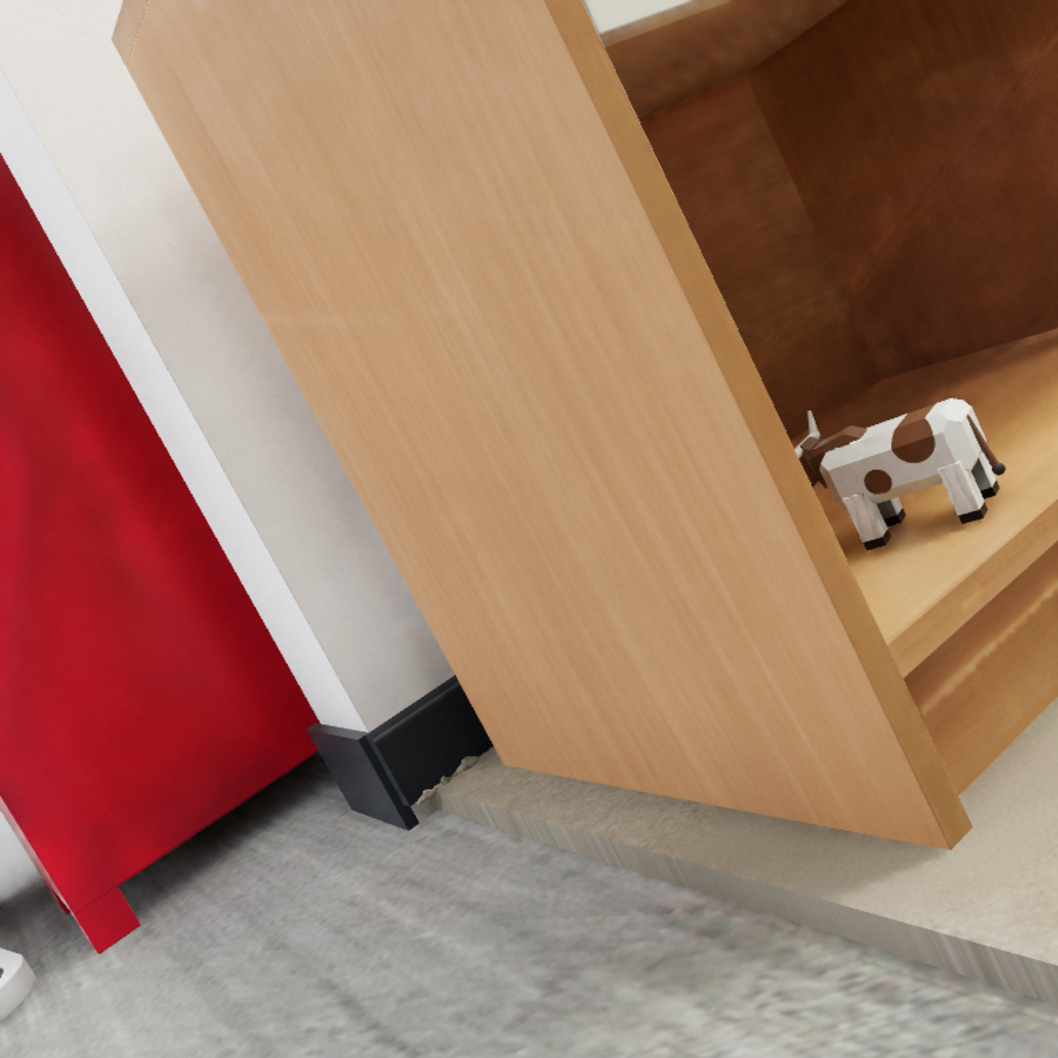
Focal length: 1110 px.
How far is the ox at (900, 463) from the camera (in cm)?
42.4
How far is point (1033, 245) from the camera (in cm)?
65.6
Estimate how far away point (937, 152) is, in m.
0.68
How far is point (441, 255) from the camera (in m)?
0.42
